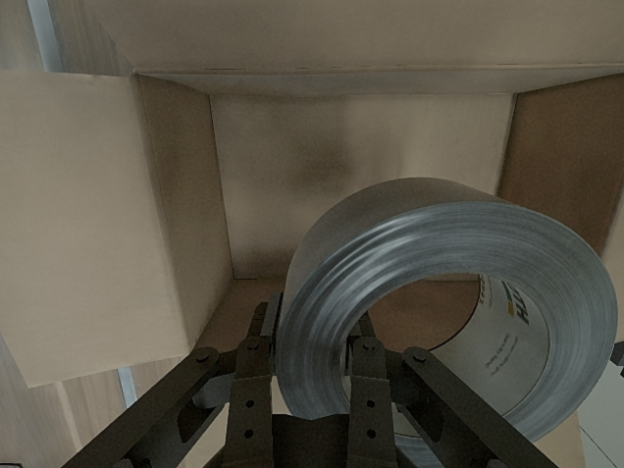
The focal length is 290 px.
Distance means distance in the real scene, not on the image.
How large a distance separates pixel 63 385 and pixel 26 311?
32.7cm

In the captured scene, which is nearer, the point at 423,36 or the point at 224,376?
the point at 224,376

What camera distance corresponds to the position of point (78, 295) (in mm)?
199

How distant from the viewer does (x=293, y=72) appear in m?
0.162

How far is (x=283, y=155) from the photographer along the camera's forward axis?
11.89 inches

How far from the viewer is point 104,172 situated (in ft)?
0.581

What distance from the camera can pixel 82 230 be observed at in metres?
0.186

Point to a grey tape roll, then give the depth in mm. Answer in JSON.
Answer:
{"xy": [564, 343], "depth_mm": 115}

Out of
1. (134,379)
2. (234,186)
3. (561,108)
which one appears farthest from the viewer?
(134,379)

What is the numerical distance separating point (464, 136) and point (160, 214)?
0.287m

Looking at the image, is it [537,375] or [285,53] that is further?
[285,53]

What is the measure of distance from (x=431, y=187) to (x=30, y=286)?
0.245 meters

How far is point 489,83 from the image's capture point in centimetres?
21.5

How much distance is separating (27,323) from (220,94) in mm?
235

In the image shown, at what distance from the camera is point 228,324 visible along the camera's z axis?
0.888 feet

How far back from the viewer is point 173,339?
0.229 meters

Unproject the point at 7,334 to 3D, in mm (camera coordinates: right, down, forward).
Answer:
(-201, 66, 193)

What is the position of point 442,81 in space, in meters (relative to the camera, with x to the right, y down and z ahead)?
(0.091, -0.106, 0.204)
